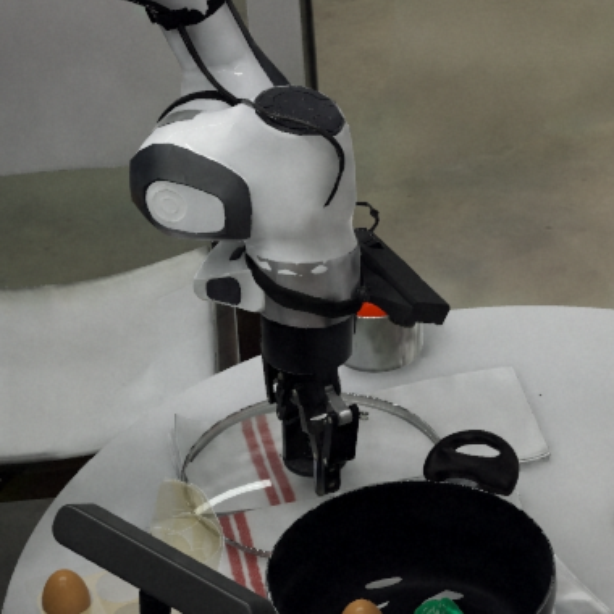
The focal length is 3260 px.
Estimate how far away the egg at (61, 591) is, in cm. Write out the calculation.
True size ~ 4.0 cm
Endpoints: (42, 591), (88, 591)
Size in pixels = 88 - 42 = 46 px
Distance from the camera = focal length * true size / size in pixels = 3260 * 4.0 / 46 = 283.5 cm
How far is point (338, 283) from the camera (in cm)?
256.2
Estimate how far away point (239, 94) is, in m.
2.59
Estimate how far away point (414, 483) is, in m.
2.80
